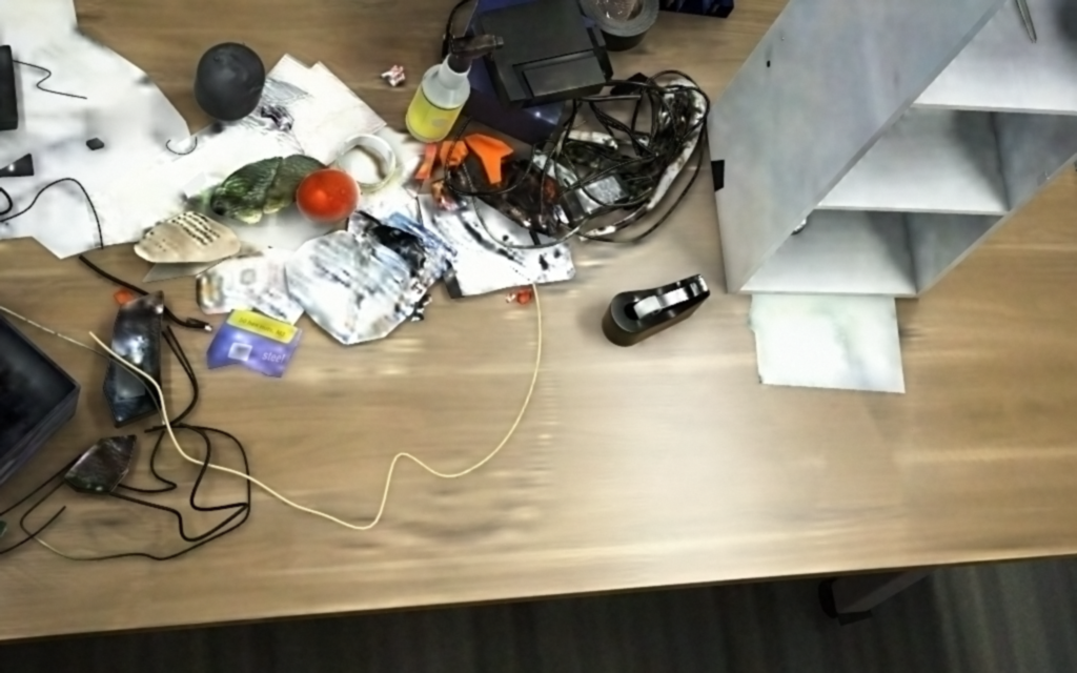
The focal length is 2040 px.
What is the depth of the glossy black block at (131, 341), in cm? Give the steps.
Real size ≈ 6.4 cm
Edge pixels: (111, 341), (160, 342)
Apparent size = √((160 − 111)² + (342 − 341)²) = 49 px
Depth = focal length × real size ÷ apparent size = 2040 × 6.4 ÷ 49 = 266.4 cm
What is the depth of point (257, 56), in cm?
283.3
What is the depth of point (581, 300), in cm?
294.0
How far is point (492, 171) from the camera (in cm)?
293.6
